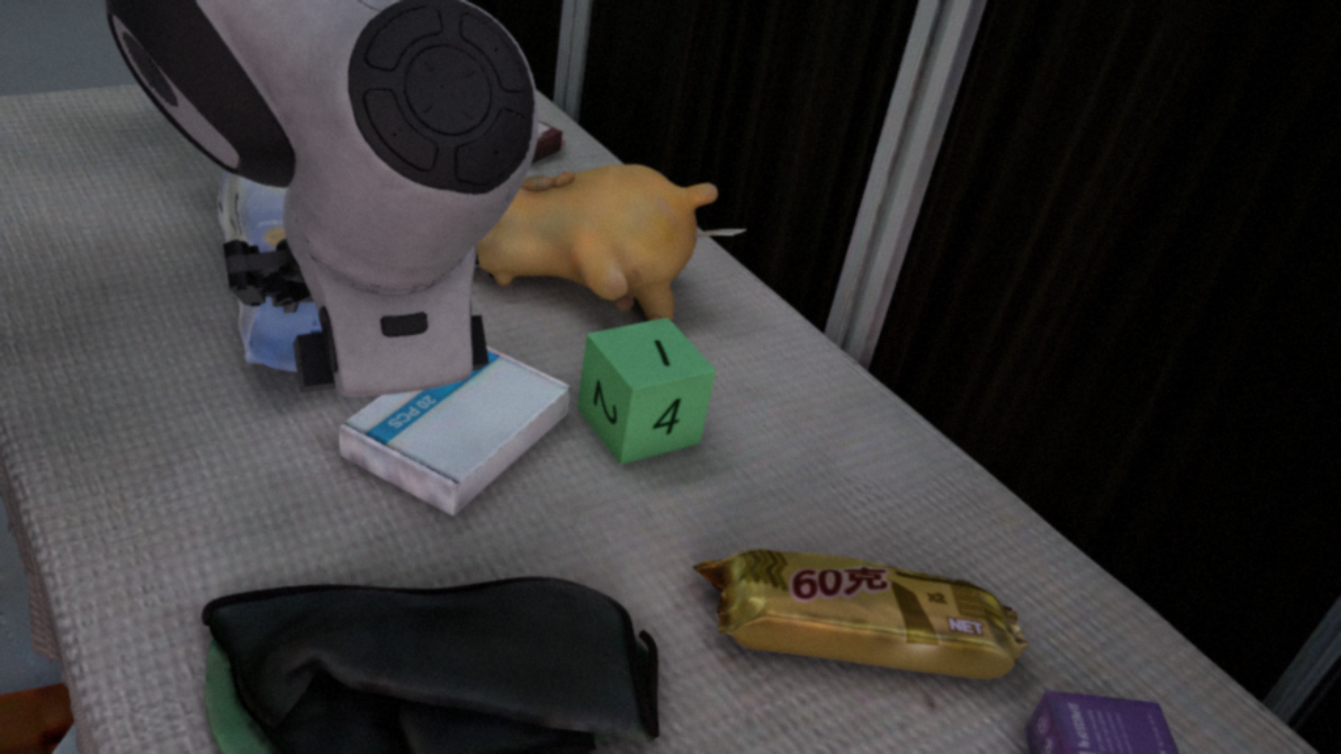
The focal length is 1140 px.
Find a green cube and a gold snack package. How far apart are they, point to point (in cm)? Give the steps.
Green cube: pixel (633, 385), depth ≈ 74.3 cm
Gold snack package: pixel (807, 615), depth ≈ 64.7 cm
Offset in the image plane ≈ 16.5 cm
Depth offset = 74.3 − 64.7 = 9.6 cm
Straight-line distance = √(offset in the image plane² + depth offset²) = √(16.5² + 9.6²) = 19.1 cm
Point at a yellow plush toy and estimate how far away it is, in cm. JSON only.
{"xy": [596, 228], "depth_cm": 88.3}
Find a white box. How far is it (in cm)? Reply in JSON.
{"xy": [496, 414], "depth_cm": 76.2}
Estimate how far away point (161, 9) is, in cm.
41.2
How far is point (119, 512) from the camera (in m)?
0.677
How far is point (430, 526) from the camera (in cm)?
70.6
